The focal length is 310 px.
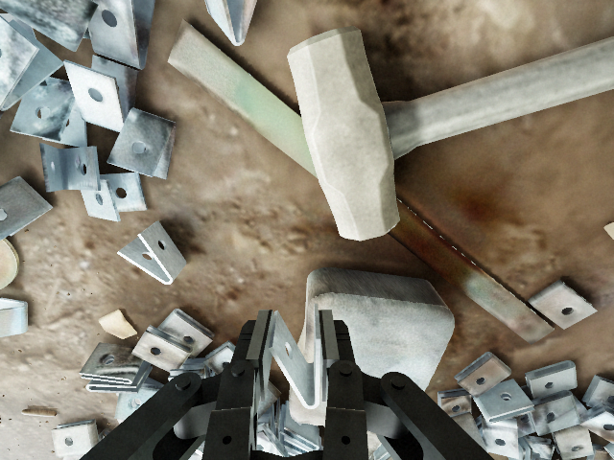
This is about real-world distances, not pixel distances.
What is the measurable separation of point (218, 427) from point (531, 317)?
0.283 meters

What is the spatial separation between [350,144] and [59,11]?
0.544 feet

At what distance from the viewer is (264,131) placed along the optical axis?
21.6 cm

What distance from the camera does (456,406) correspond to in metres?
0.310

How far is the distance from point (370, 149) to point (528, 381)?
28.7 centimetres

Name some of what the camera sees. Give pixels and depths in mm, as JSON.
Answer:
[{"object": "open bracket", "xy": [91, 97], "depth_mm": 195}, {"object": "hammer", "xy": [343, 164], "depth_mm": 178}, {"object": "grey metal bracket", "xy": [304, 376], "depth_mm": 167}, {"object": "flat steel strip", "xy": [187, 54], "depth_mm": 199}, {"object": "closed bracket", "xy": [541, 383], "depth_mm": 290}]

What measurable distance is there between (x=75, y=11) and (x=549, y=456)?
0.526 metres

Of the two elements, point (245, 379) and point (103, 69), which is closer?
point (245, 379)

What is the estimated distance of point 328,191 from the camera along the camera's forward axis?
19.0 centimetres

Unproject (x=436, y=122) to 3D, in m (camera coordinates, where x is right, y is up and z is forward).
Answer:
(0.072, 0.060, 0.175)

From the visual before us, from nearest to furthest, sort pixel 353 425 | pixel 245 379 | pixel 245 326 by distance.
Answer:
pixel 353 425 < pixel 245 379 < pixel 245 326

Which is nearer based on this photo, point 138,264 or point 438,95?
point 438,95

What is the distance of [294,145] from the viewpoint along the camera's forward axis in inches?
8.62

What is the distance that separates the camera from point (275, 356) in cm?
14.3

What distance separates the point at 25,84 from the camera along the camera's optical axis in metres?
0.172

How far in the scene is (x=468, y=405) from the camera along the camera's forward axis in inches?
11.85

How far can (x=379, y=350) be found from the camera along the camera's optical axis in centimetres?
23.3

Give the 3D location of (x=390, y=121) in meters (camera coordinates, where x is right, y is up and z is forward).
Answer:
(0.047, 0.061, 0.173)
